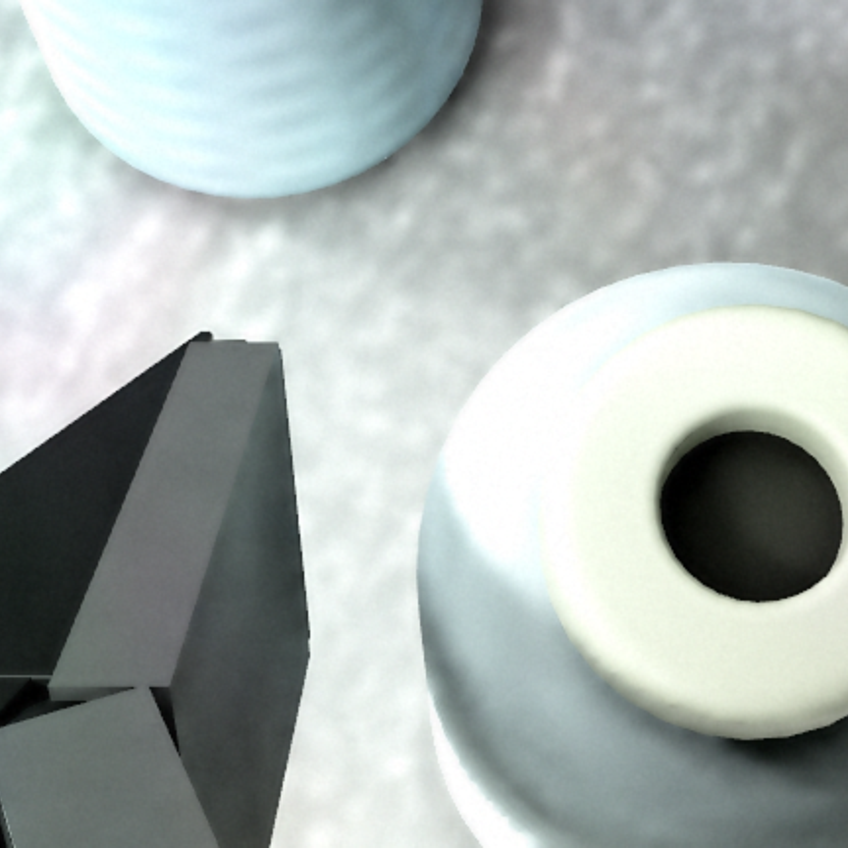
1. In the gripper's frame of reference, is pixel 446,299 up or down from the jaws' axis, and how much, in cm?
2.4cm down
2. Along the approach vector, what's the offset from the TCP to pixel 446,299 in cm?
~7.5cm
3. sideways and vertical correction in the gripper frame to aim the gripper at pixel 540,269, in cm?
1.3cm left, 2.1cm down
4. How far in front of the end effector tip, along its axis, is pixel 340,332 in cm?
~7.2cm
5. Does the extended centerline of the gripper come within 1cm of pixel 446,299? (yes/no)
No
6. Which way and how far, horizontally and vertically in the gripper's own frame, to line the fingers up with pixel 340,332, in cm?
3.7cm left, 2.6cm down
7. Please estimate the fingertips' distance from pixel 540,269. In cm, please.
~8.2cm
